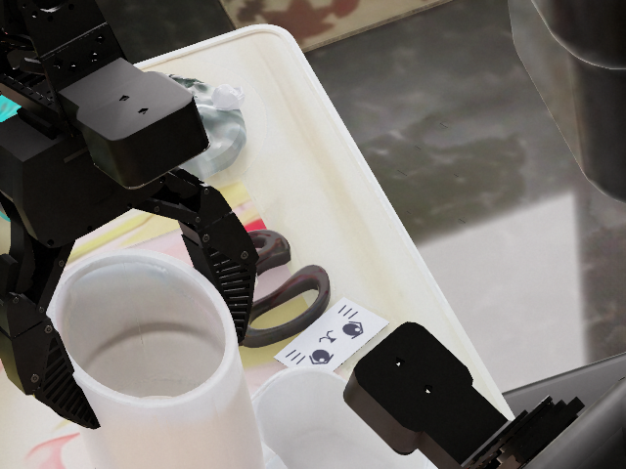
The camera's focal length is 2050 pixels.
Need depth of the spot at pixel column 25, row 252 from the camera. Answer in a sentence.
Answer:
Seen from the camera, the spot at pixel column 25, row 252 lies at a depth of 106.0 cm.
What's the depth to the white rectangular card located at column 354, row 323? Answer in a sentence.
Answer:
The distance between the camera and the white rectangular card located at column 354, row 323 comes out to 139.8 cm.
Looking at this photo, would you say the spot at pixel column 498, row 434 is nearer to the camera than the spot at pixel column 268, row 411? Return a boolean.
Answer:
true
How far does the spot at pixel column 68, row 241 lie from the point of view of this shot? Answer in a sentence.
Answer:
The spot at pixel column 68, row 241 appears at a camera distance of 105.1 cm.
